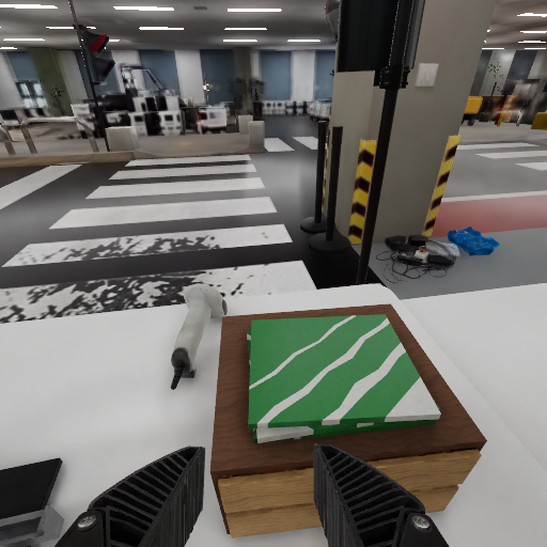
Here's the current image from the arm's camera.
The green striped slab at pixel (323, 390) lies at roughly 24.8 cm from the camera.
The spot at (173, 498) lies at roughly 10.1 cm from the camera.
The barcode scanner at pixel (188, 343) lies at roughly 42.3 cm from the camera.
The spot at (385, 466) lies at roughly 22.6 cm from the camera.
